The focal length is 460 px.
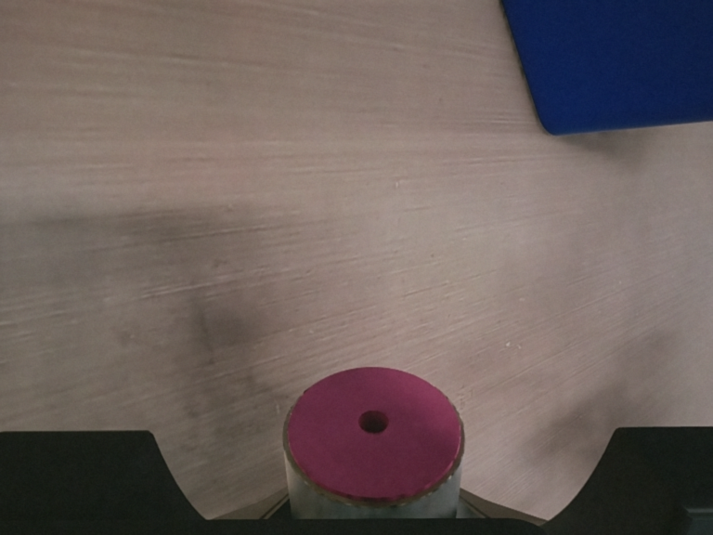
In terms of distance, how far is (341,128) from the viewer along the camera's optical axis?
255mm

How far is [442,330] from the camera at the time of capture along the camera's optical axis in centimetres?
31.6

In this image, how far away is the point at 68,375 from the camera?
18.4 centimetres

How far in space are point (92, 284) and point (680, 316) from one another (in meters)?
0.654

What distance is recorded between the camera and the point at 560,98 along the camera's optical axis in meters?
0.339

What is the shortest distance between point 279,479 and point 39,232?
16.7 centimetres

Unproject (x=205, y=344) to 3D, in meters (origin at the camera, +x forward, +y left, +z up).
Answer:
(0.217, 0.072, -0.036)

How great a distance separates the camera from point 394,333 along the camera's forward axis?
289mm

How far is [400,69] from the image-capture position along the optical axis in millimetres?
278

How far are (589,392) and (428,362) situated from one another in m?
0.237

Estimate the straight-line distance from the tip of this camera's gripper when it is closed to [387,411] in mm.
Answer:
55

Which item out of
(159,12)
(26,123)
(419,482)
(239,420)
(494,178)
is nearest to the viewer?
(419,482)

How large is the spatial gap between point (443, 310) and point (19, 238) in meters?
0.239

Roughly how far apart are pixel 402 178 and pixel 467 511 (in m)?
0.211

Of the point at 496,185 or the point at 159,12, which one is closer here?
the point at 159,12

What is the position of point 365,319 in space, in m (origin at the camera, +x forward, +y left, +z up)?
(0.274, -0.005, -0.031)

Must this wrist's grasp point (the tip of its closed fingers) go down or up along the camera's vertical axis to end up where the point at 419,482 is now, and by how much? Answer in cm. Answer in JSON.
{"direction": "up", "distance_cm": 3.0}

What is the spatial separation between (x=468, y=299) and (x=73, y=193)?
0.249 metres

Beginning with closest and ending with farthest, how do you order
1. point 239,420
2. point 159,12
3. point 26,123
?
point 26,123
point 159,12
point 239,420

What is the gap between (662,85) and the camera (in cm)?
28.6

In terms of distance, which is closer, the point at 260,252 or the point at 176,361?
the point at 176,361

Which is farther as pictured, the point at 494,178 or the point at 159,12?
the point at 494,178

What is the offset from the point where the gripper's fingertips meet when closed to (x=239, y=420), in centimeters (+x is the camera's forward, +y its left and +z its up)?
(7.9, 6.3, -0.3)

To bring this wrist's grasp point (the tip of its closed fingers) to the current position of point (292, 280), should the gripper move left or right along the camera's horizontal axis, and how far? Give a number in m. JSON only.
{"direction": "left", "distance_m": 0.037}

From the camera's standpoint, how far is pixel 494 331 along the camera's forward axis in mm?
351

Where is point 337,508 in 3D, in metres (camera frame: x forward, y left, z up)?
(0.092, 0.004, -0.048)

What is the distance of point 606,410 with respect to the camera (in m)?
0.474
